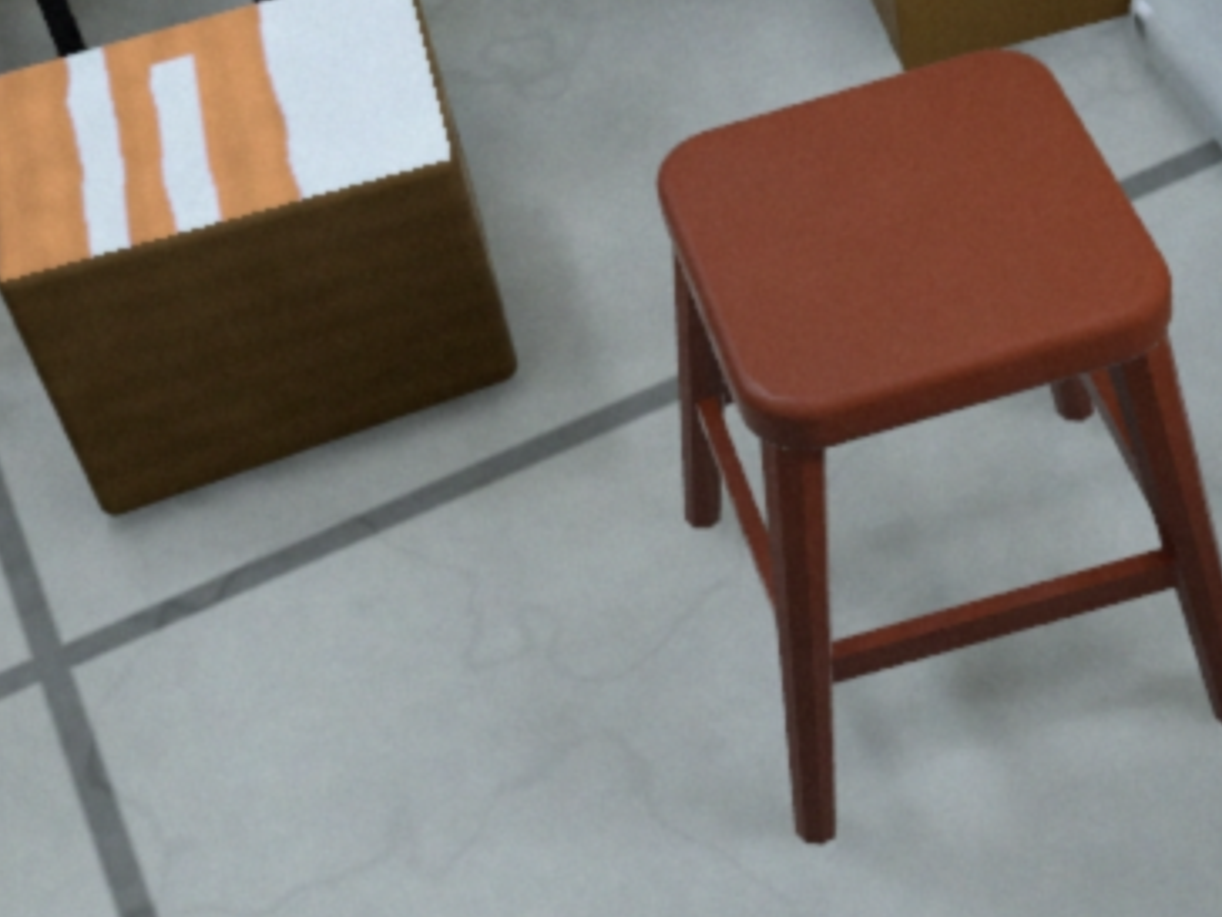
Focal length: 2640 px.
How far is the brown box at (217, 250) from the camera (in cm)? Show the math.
Real size ≈ 42.1 cm
Endpoints: (7, 310), (470, 178)
Size in pixels = √((470 - 7)² + (310 - 178)²) = 481 px
Depth = focal length · real size / size in pixels = 2640 · 42.1 / 481 = 231.1 cm
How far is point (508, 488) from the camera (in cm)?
242.0
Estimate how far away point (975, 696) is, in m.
2.14
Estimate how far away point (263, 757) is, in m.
2.27
